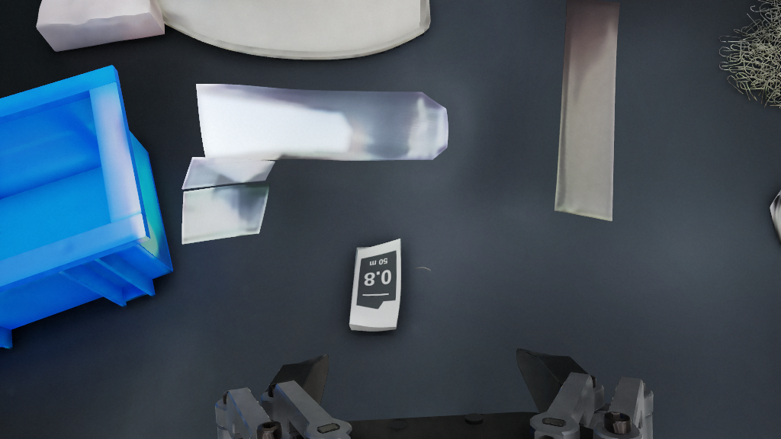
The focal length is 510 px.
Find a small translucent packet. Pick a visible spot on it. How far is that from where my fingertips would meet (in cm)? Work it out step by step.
Where the fingertips would meet: at (421, 354), depth ≈ 22.8 cm
Small translucent packet: at (218, 214), depth ≈ 35.3 cm
Forward = object depth - fingertip depth = 35.3 - 22.8 = 12.5 cm
Right of the fingertips ≈ -13.3 cm
Down from the fingertips ≈ -6.4 cm
Distance = √(forward² + right² + down²) = √(12.5² + (-13.3)² + (-6.4)²) = 19.3 cm
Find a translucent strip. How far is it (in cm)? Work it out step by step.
Location: (586, 78)
Edge pixels: (561, 109), (614, 110)
Span in the image = √((614 - 561)² + (110 - 109)²) = 53 px
Actual span ≈ 3.9 cm
Depth = focal length × actual span / span in the image = 510 × 3.9 / 53 = 37.5 cm
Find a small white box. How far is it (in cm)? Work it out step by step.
Location: (374, 280)
Edge pixels: (372, 331), (381, 244)
Span in the image = √((381 - 372)² + (331 - 244)²) = 87 px
Actual span ≈ 5.6 cm
Depth = focal length × actual span / span in the image = 510 × 5.6 / 87 = 32.8 cm
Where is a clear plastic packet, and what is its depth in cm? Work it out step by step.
Location: (328, 126)
Edge pixels: (199, 120), (448, 130)
Span in the image = √((448 - 199)² + (130 - 120)²) = 249 px
Actual span ≈ 18.9 cm
Depth = focal length × actual span / span in the image = 510 × 18.9 / 249 = 38.7 cm
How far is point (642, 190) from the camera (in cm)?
35.3
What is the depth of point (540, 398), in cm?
18.6
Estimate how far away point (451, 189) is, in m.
0.358
